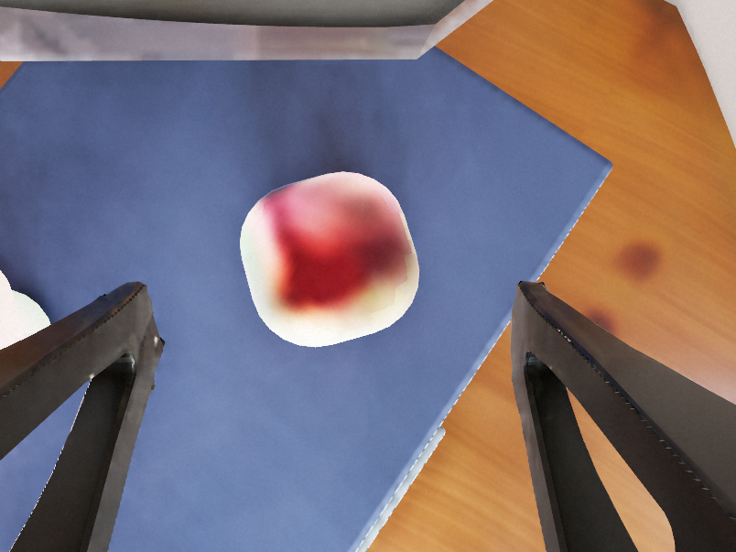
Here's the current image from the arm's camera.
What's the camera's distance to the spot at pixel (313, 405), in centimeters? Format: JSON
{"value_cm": 16.7}
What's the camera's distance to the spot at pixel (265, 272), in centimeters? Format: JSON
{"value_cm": 11.9}
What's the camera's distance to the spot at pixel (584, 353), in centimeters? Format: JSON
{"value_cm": 8.2}
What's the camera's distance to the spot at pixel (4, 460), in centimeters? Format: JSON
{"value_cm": 16.5}
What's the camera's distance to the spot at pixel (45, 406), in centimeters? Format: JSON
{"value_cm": 7.9}
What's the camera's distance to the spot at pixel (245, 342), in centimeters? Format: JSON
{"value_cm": 16.9}
